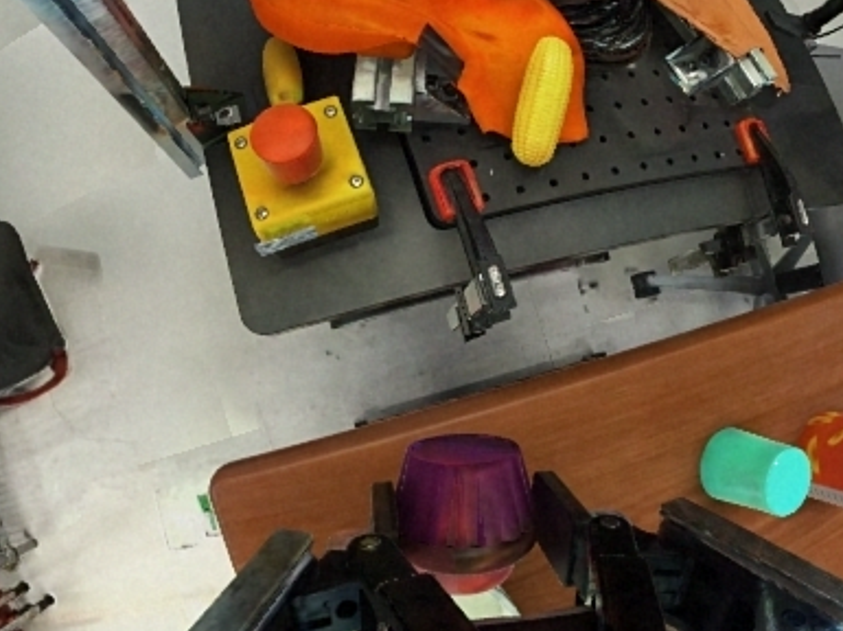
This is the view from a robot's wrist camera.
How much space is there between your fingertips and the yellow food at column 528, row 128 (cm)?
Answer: Approx. 24.4cm
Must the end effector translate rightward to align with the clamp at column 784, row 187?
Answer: Yes
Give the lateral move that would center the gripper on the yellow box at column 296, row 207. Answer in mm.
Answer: Left by 71mm
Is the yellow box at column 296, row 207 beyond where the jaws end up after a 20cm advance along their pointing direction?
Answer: No
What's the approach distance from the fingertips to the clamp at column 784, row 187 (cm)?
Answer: Approx. 15.7cm
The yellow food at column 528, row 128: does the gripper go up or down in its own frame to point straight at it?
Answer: Up
